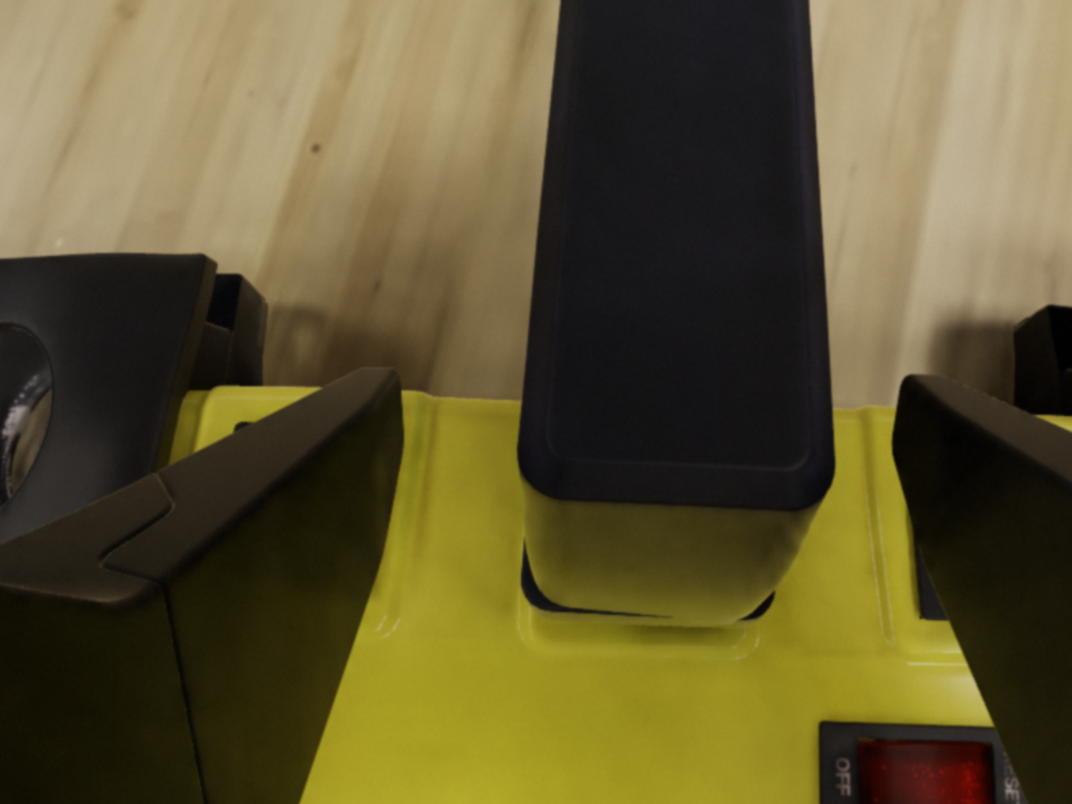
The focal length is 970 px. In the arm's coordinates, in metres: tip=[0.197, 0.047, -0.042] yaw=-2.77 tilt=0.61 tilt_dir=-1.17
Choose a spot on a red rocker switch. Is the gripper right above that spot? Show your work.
Red rocker switch: pixel (950, 770)
Spot straight below the gripper: (640, 437)
Gap right in the picture ≈ 0.047 m
Gap up in the picture ≈ -0.050 m
Picture right, in the arm's axes = (cos(yaw), sin(yaw)) = (cos(-2.77), sin(-2.77)) = (-0.932, -0.363)
Picture up, in the arm's axes = (-sin(yaw), cos(yaw)) = (0.363, -0.932)
Move = gap right × picture right + gap up × picture up = 0.047 × (-0.932, -0.363) + (-0.050) × (0.363, -0.932) = (-0.062, 0.030) m
Goal = tip + move = (0.197, 0.047) + (-0.062, 0.030) = (0.135, 0.077) m
Distance to move = √((-0.062)² + 0.030²) = 0.069 m
Lined up (within 0.02 m)? 0.069 ≥ 0.02, so no
